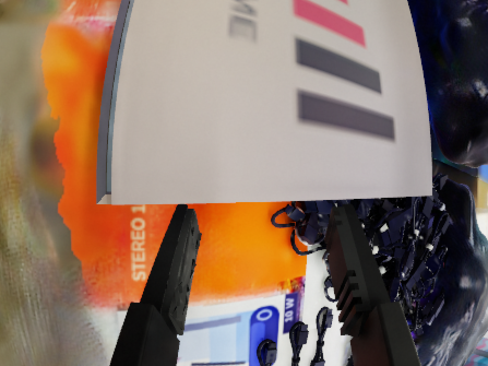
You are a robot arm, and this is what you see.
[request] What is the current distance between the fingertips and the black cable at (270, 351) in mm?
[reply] Something like 174 mm.
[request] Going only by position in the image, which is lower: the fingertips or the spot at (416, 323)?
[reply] The spot at (416, 323) is lower in the image.
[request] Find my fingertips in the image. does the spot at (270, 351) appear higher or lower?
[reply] The spot at (270, 351) is lower in the image.
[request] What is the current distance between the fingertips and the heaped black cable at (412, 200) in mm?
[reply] Something like 204 mm.
